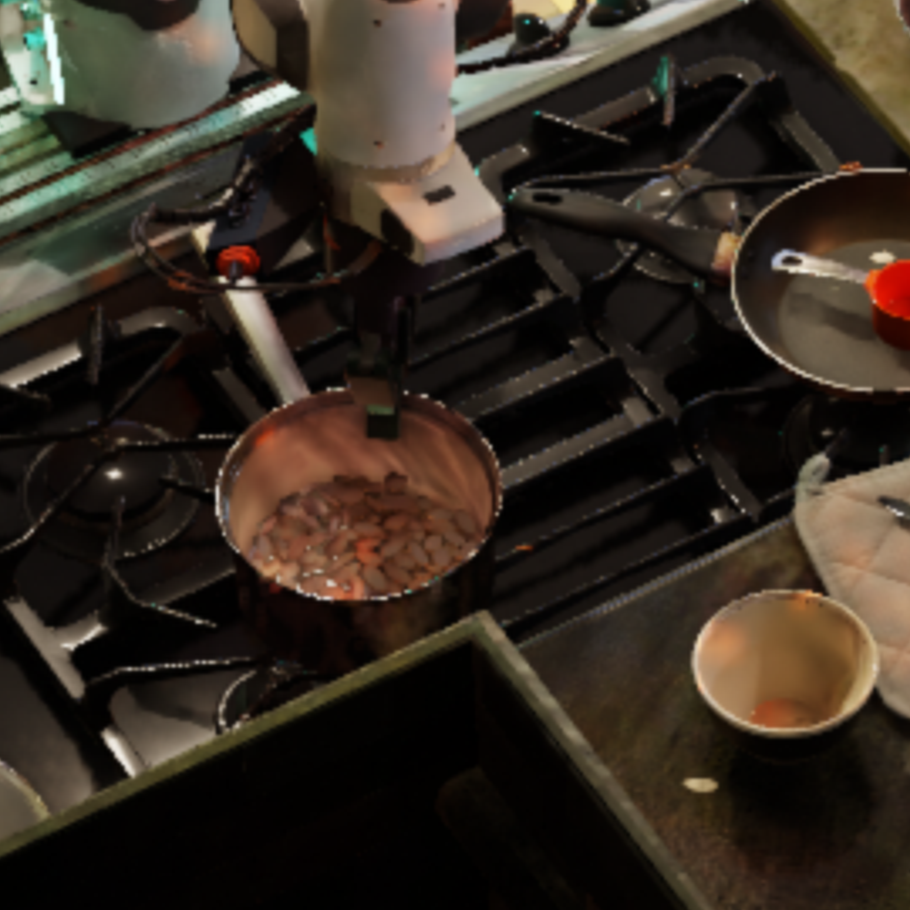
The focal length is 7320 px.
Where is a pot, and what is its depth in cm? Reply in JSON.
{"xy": [318, 638], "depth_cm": 459.3}
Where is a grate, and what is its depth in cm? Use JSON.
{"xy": [500, 251], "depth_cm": 496.1}
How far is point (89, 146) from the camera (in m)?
5.138
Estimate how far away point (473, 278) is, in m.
4.909
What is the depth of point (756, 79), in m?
5.073
